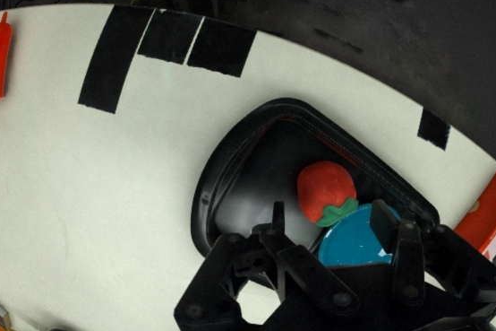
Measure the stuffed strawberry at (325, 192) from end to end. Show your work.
Actual size ≈ 5.2 cm
Edge pixels: (315, 162), (335, 222)
Apparent size = √((335 - 315)² + (222 - 162)²) = 63 px
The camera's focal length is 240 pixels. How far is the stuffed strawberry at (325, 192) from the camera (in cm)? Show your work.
Distance = focal length × actual size / apparent size = 240 × 5.2 / 63 = 19.8 cm
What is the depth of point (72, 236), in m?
0.20
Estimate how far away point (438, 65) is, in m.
0.99
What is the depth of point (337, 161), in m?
0.22
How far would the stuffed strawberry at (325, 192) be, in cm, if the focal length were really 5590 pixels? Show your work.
Distance = focal length × actual size / apparent size = 5590 × 5.2 / 63 = 461.4 cm
